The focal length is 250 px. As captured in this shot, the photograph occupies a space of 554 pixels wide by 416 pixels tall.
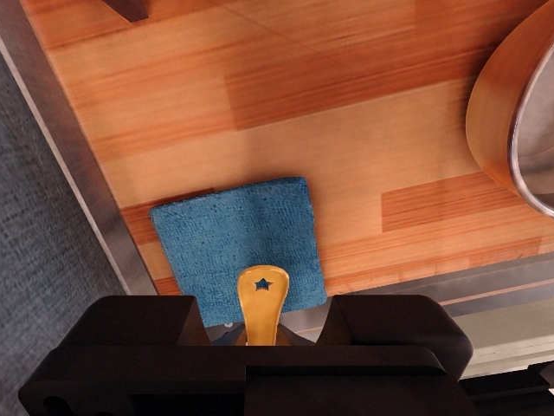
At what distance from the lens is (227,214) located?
16.0 centimetres

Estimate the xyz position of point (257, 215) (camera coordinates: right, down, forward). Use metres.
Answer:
(-0.014, 0.005, 0.162)

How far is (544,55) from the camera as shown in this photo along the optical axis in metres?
0.11

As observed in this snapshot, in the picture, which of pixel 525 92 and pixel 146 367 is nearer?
pixel 146 367

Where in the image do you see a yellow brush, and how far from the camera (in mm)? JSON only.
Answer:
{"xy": [253, 307], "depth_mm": 143}

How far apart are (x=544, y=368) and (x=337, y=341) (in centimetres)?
44.6

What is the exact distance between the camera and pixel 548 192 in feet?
0.54

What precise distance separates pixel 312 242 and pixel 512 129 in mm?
111

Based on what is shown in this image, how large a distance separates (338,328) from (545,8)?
0.17m

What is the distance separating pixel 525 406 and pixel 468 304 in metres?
0.25

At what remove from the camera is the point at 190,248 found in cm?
16.6

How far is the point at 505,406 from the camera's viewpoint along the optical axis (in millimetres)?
259

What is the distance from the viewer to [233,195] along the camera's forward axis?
0.511ft

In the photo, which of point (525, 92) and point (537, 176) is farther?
point (537, 176)

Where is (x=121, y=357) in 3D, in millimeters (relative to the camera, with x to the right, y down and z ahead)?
(-22, 21, 34)

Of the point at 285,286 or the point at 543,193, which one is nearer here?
the point at 285,286

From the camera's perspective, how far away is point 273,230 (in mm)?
167

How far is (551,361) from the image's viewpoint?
0.33m
